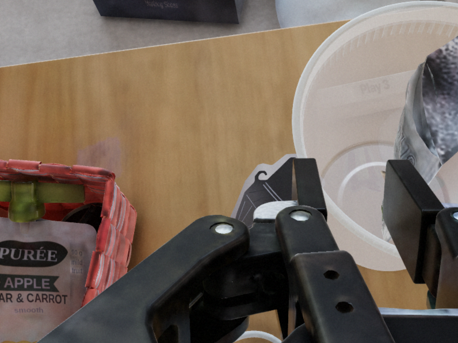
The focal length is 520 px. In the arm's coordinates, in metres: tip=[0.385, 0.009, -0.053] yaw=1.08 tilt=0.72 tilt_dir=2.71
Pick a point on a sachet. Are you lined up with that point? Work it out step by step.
Sachet: pixel (424, 139)
Going straight down, the gripper lands at: (339, 208)
Gap right in the picture ≈ 0.039 m
Gap up in the picture ≈ 0.033 m
Picture right, in the arm's axes = (cos(yaw), sin(yaw)) = (cos(1.08), sin(1.08)) = (0.471, 0.882)
Picture up, in the arm's axes = (-sin(yaw), cos(yaw)) = (-0.882, 0.471)
Move = gap right * picture right + gap up * picture up = 0.039 * (0.471, 0.882) + 0.033 * (-0.882, 0.471) = (-0.011, 0.050) m
New position = tip + move = (0.385, 0.009) + (-0.011, 0.050) = (0.374, 0.059) m
Distance to move = sqrt((-0.011)^2 + 0.050^2) = 0.051 m
Lined up (within 0.02 m)? 0.051 >= 0.02, so no
